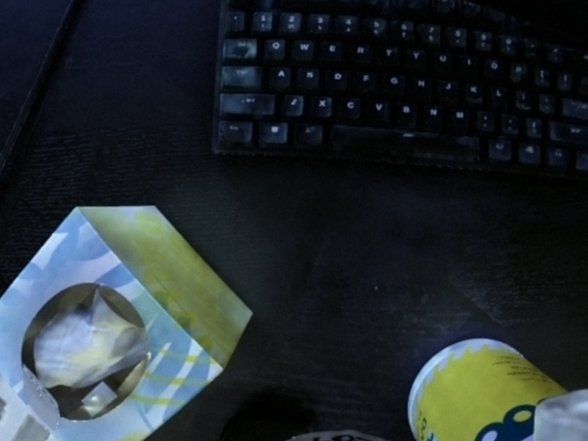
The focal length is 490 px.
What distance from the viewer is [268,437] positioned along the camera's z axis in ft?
1.068

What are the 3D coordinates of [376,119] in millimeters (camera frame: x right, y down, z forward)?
(55, -68, 319)

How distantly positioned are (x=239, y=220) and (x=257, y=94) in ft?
0.309

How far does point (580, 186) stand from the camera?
1.135ft

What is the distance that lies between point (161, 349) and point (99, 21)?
0.915ft

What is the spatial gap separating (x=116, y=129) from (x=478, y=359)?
31.9cm

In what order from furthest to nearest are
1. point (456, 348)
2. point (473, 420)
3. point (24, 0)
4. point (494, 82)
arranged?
1. point (24, 0)
2. point (456, 348)
3. point (494, 82)
4. point (473, 420)

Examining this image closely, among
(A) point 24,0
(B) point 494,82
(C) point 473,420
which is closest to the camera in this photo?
(C) point 473,420

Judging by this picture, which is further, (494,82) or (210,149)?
(210,149)

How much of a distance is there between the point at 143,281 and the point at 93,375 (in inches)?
3.09

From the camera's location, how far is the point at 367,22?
1.012 ft

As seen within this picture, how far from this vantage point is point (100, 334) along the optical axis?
0.238 meters

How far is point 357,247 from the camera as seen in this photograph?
0.357 m

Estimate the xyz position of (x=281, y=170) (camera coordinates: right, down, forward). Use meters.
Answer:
(-0.009, -0.037, 0.357)

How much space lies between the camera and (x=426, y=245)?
1.162 ft

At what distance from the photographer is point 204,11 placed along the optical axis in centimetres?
35.6

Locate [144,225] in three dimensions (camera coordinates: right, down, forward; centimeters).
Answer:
(-9.7, 0.3, 30.5)

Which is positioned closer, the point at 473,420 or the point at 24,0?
the point at 473,420

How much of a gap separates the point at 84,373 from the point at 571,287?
1.192 ft

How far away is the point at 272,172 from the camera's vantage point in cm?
35.8

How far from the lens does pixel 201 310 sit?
275 millimetres

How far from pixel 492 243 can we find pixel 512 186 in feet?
0.154

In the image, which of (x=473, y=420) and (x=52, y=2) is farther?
(x=52, y=2)
